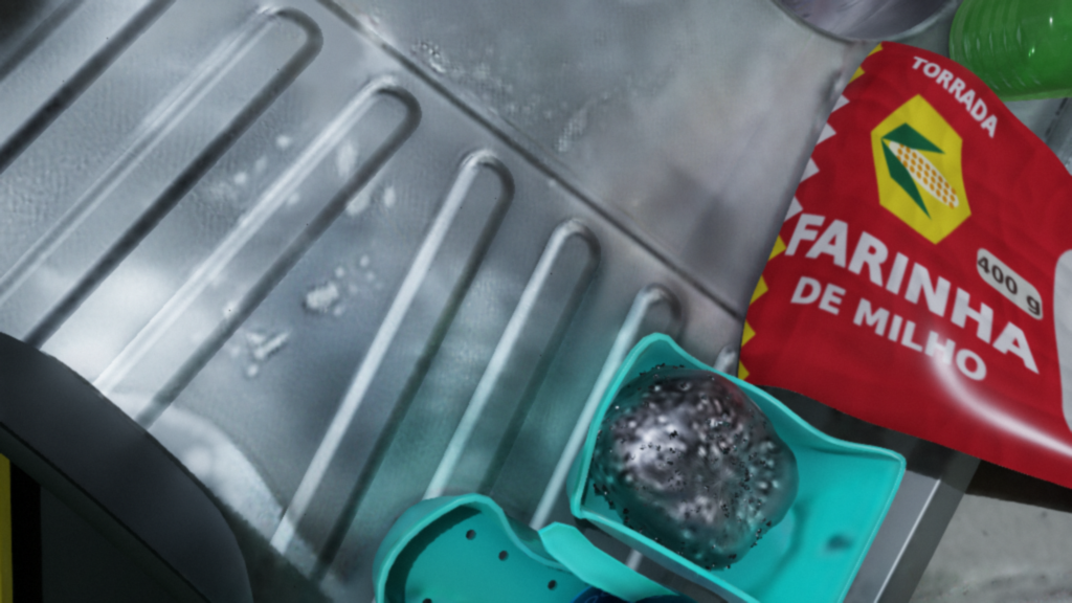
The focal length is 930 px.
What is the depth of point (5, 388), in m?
0.249
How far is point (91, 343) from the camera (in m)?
0.330
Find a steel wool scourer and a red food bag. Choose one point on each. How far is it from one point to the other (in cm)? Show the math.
Steel wool scourer: at (671, 421), depth: about 35.3 cm
Red food bag: at (910, 226), depth: about 38.4 cm
Difference in the image plane: about 12.9 cm
Depth difference = 38.4 - 35.3 = 3.1 cm
Straight-line distance = sqrt(difference in the image plane^2 + depth difference^2) = sqrt(12.9^2 + 3.1^2) = 13.3 cm
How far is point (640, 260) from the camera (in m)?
0.404
